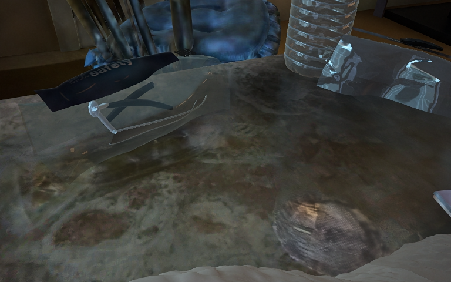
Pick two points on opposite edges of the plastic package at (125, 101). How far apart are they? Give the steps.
True size ≈ 6.1 cm
Endpoints: (107, 64), (145, 143)
Apparent size = √((145 - 107)² + (143 - 64)²) = 88 px
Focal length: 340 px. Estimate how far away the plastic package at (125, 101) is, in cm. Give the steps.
Depth = focal length · true size / apparent size = 340 · 6.1 / 88 = 23.6 cm
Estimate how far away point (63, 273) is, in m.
0.18
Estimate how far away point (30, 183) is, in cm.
23.0
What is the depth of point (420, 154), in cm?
26.7
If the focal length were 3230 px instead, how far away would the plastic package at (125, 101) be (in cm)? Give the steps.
Depth = focal length · true size / apparent size = 3230 · 6.1 / 88 = 223.9 cm
